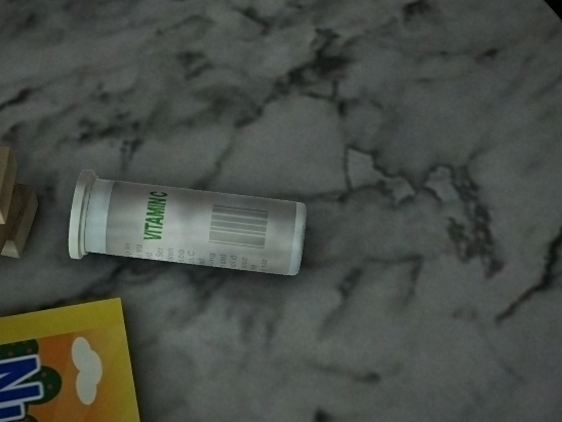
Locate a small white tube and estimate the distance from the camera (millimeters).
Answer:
(235, 238), 405 millimeters

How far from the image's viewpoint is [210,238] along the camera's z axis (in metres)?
0.405

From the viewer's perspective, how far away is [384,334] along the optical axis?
41.8cm

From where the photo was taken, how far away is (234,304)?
42.1 cm

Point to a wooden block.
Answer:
[30,200]

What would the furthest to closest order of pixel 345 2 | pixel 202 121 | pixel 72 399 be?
pixel 345 2 → pixel 202 121 → pixel 72 399

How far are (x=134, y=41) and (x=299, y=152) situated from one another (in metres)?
0.090

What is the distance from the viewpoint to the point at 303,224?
1.335ft

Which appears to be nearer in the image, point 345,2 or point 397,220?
point 397,220

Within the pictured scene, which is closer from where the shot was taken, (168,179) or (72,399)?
(72,399)

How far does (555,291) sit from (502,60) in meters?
0.111

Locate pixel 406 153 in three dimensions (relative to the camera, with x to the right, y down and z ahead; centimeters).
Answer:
(5.2, -2.4, 45.8)

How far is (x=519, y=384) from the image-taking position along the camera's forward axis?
0.411 meters

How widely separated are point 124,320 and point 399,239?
0.371 feet

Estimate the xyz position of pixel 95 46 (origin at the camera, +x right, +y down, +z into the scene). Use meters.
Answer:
(-0.080, -0.071, 0.476)

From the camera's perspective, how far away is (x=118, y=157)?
45.0 centimetres

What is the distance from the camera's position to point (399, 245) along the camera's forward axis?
0.437 m

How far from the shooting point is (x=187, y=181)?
446 mm

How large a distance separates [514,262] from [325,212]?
0.077 m
